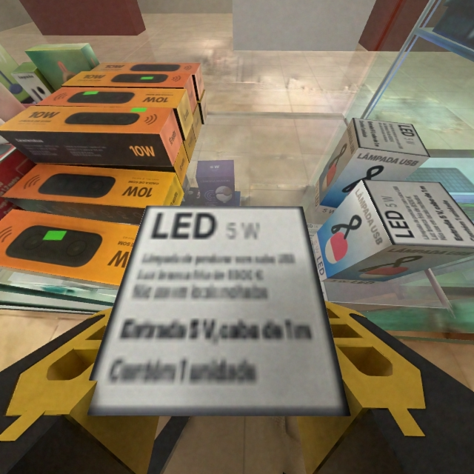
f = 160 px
Quick check: width of the white led bulb box seen at (244, 315)? No need to be exact. Tell me briefly.
Best guess: 6 centimeters.

farther from camera: the white led bulb box seen at (244, 315) or the orange speaker box seen at (151, 131)? Tell me briefly.
That's the orange speaker box.

Can you tell how far the glass panel seen at (72, 309) is from the camera? No need to be exact. Tell me briefly.
About 25 centimeters from the camera.

